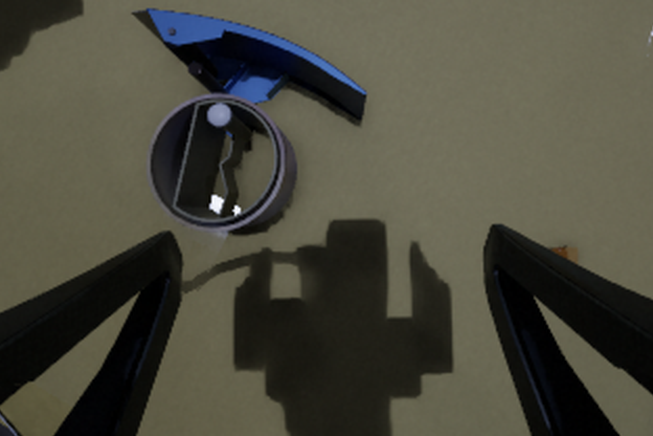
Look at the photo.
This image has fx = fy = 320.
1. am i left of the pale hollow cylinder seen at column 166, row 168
No.
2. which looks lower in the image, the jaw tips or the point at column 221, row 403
The point at column 221, row 403.
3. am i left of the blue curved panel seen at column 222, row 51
No.
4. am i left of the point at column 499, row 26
Yes.
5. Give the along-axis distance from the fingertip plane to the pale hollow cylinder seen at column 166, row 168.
Approximately 10.4 centimetres.
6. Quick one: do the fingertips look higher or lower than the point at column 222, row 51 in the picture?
Lower.
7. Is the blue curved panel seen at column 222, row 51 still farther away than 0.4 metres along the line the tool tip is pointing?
No.
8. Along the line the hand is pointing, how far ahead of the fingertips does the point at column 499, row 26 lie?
Approximately 19.6 centimetres.
